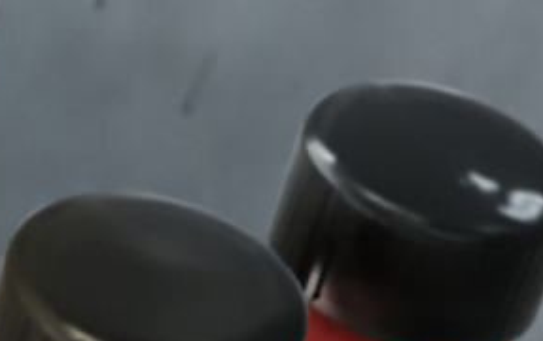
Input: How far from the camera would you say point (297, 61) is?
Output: The camera is 782 millimeters from point (297, 61).
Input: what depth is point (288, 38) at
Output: Estimated at 778 millimeters.
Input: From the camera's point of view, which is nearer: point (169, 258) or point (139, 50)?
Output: Point (169, 258), by the look of it.
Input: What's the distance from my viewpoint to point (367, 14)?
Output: I'd say 778 millimeters.
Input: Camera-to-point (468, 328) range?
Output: I'd estimate 379 millimeters.
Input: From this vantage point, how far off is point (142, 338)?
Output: It's roughly 338 millimeters from the lens.
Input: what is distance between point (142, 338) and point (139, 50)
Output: Somewhere around 437 millimeters.
